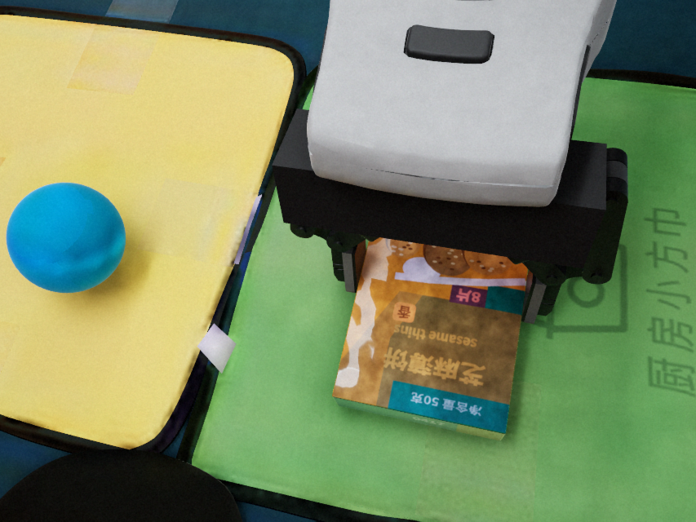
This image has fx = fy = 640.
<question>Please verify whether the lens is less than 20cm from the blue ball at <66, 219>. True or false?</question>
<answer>false</answer>
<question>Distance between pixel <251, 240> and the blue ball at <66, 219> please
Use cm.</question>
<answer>10.4cm</answer>
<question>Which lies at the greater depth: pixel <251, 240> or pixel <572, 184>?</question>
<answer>pixel <251, 240></answer>
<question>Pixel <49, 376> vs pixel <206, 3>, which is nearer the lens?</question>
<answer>pixel <49, 376></answer>
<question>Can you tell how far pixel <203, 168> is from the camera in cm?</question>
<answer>41.3cm</answer>
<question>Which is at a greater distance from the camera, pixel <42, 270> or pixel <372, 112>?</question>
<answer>pixel <42, 270></answer>
